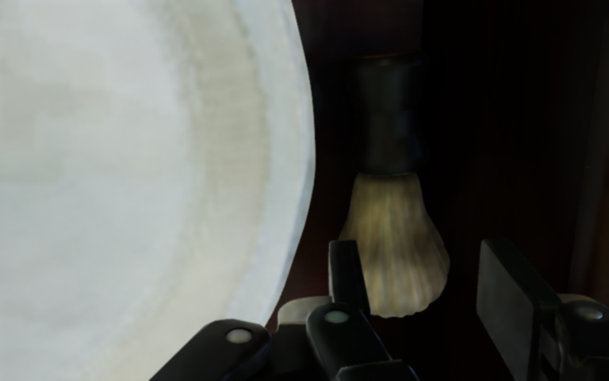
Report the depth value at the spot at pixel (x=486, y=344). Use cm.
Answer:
27.6
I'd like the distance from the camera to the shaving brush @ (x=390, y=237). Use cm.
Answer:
25.9
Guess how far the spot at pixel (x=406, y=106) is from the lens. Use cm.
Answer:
25.3
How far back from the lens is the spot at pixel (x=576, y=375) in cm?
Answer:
10.6
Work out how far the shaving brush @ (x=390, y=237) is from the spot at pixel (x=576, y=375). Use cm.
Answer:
15.4
